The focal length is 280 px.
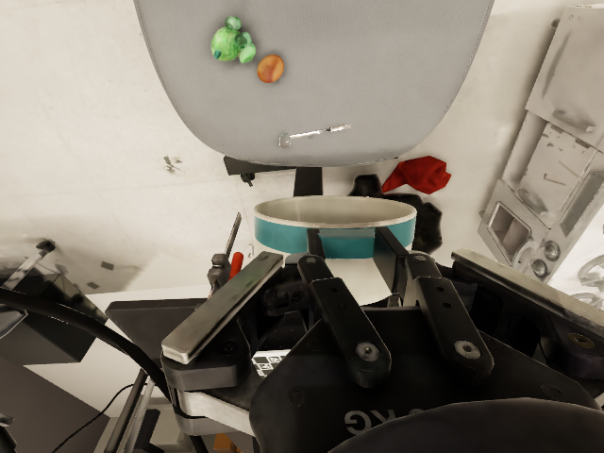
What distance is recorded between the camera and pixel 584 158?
70.1 cm

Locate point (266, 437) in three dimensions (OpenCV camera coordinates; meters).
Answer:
(-0.008, 0.045, 0.061)

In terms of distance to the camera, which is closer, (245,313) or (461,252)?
(245,313)

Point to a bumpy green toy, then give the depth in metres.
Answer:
[233, 41], 0.383 metres

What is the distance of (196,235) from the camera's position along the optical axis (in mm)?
1396

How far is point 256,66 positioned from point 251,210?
0.893 meters

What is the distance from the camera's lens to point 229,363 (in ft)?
0.243

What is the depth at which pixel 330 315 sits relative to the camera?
0.280 ft

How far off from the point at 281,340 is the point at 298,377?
0.415 metres

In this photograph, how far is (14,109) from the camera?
3.412 ft

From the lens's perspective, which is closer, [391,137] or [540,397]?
[540,397]

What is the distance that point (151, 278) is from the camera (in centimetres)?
162.4

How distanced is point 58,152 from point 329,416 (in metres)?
1.496

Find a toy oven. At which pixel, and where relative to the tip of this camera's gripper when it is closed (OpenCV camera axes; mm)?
(517, 226), offset (704, -7, 792)

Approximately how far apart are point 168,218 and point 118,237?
321 mm

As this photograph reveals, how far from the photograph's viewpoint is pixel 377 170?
113.3cm

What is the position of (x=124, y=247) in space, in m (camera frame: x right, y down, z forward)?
(-0.919, 0.110, 1.472)

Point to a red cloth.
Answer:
(422, 177)

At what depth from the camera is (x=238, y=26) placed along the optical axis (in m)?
0.376

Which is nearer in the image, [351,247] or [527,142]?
[351,247]
